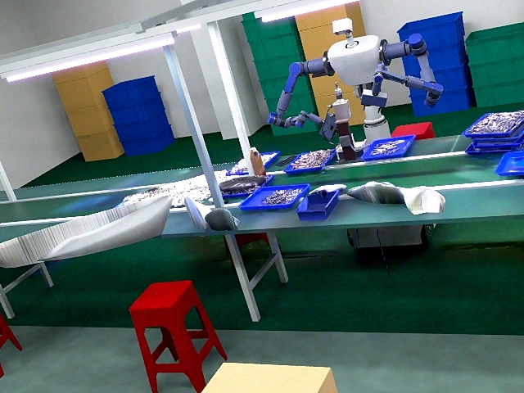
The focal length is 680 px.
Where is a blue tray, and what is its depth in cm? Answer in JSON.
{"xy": [401, 146], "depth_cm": 410.9}
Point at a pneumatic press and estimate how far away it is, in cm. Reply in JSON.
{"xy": [344, 134], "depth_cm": 408.8}
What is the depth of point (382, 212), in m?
3.306
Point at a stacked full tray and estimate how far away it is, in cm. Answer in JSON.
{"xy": [469, 135], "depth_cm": 362.1}
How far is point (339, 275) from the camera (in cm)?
449.4
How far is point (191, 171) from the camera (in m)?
4.865
